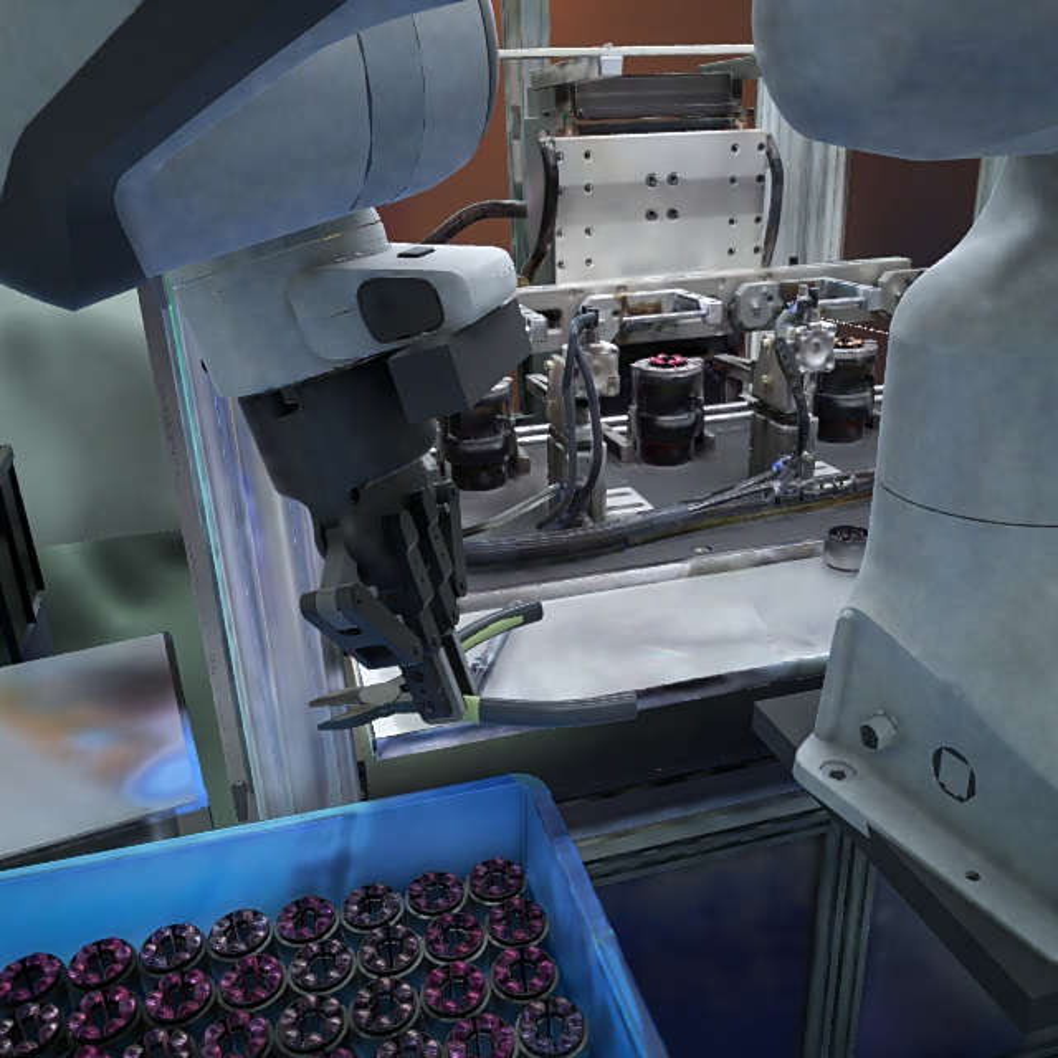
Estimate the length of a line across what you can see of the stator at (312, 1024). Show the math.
Physical size ≈ 3.5 cm
Endpoints: (274, 1030), (348, 1020)
Size in the image = √((348 − 274)² + (1030 − 1020)²) = 75 px
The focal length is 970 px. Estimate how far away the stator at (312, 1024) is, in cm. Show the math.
Distance = focal length × physical size ÷ size in the image = 970 × 3.5 ÷ 75 = 45.3 cm
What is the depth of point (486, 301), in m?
0.361
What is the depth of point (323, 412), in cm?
37.9
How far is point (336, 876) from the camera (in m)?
0.564
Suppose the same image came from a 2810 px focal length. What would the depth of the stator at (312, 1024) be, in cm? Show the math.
Distance = focal length × physical size ÷ size in the image = 2810 × 3.5 ÷ 75 = 131.1 cm
